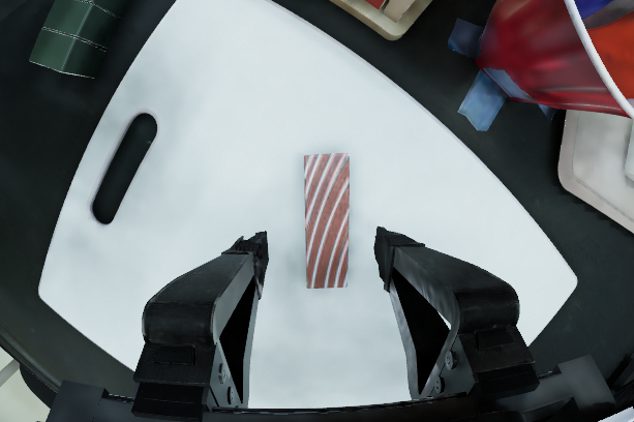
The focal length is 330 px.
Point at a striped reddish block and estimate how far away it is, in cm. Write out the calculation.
Position in the image: (323, 254)
Endpoints: (326, 154), (326, 288)
Size in pixels = 288 - 154 = 134 px
True size ≈ 7.6 cm
Depth = focal length × true size / size in pixels = 330 × 7.6 / 134 = 18.7 cm
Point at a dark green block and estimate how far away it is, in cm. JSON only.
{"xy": [96, 32], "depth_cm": 14.1}
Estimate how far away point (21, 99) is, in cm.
16.9
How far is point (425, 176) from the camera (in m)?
0.18
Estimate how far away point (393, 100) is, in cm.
16.9
